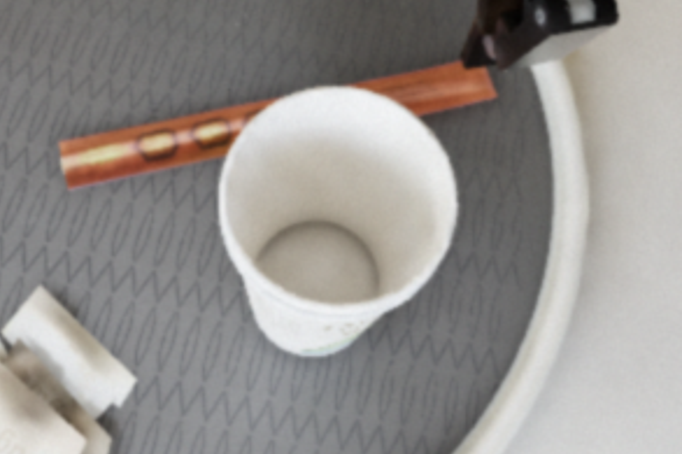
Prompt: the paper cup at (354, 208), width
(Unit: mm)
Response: 86 mm

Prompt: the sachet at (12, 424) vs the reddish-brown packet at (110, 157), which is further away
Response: the reddish-brown packet

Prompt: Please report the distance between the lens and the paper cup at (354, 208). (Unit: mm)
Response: 430 mm

